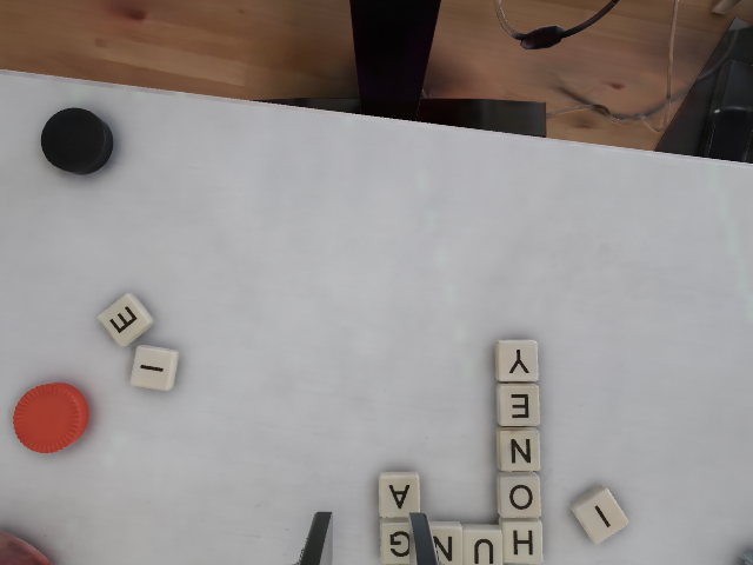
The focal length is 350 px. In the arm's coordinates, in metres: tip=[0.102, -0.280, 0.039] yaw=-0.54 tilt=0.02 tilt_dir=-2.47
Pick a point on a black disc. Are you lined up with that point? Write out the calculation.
Black disc: pixel (92, 139)
Going straight down, the gripper lands at: (371, 497)
Error right in the picture ≈ -0.137 m
Error up in the picture ≈ 0.176 m
Picture right, in the arm's axes = (cos(yaw), sin(yaw)) = (cos(-0.54), sin(-0.54)) = (0.858, -0.514)
Picture up, in the arm's axes = (-sin(yaw), cos(yaw)) = (0.514, 0.858)
Move = error right * picture right + error up * picture up = -0.137 * (0.858, -0.514) + 0.176 * (0.514, 0.858) = (-0.027, 0.221) m
Goal = tip + move = (0.102, -0.280) + (-0.027, 0.221) = (0.075, -0.059) m
Distance to move = sqrt((-0.027)^2 + 0.221^2) = 0.223 m
Lined up (within 0.02 m)? 0.223 >= 0.02, so no
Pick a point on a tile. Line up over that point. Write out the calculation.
Tile: pixel (401, 497)
Going straight down, the gripper lands at: (371, 497)
Error right in the picture ≈ 0.015 m
Error up in the picture ≈ 0.003 m
Picture right, in the arm's axes = (cos(yaw), sin(yaw)) = (cos(-0.54), sin(-0.54)) = (0.858, -0.514)
Picture up, in the arm's axes = (-sin(yaw), cos(yaw)) = (0.514, 0.858)
Move = error right * picture right + error up * picture up = 0.015 * (0.858, -0.514) + 0.003 * (0.514, 0.858) = (0.014, -0.005) m
Goal = tip + move = (0.102, -0.280) + (0.014, -0.005) = (0.116, -0.285) m
Distance to move = sqrt(0.014^2 + (-0.005)^2) = 0.015 m
Lined up before the move (within 0.02 m)? 0.015 < 0.02, so yes
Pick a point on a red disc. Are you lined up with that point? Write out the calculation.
Red disc: pixel (42, 407)
Going straight down, the gripper lands at: (371, 497)
Error right in the picture ≈ -0.156 m
Error up in the picture ≈ 0.045 m
Picture right, in the arm's axes = (cos(yaw), sin(yaw)) = (cos(-0.54), sin(-0.54)) = (0.858, -0.514)
Picture up, in the arm's axes = (-sin(yaw), cos(yaw)) = (0.514, 0.858)
Move = error right * picture right + error up * picture up = -0.156 * (0.858, -0.514) + 0.045 * (0.514, 0.858) = (-0.111, 0.119) m
Goal = tip + move = (0.102, -0.280) + (-0.111, 0.119) = (-0.009, -0.161) m
Distance to move = sqrt((-0.111)^2 + 0.119^2) = 0.163 m
Lined up (within 0.02 m)? 0.163 >= 0.02, so no
